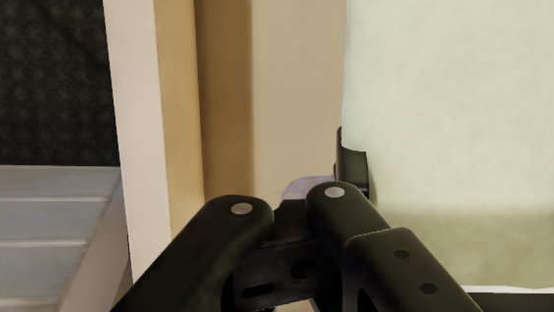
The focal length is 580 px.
> Which sits further from the lens, pixel (305,188) or pixel (89,13)?
pixel (89,13)
> what depth is pixel (513,254) at
I need it in inches.
5.9 in
> Between pixel (69,255) and pixel (501,83), which is nearer the lens?
pixel (501,83)
> How far from the camera would you say pixel (494,253) is, in inches?
5.9 in
> Say whether pixel (363,72) is located less than 12 in from the camera that shot this.
yes
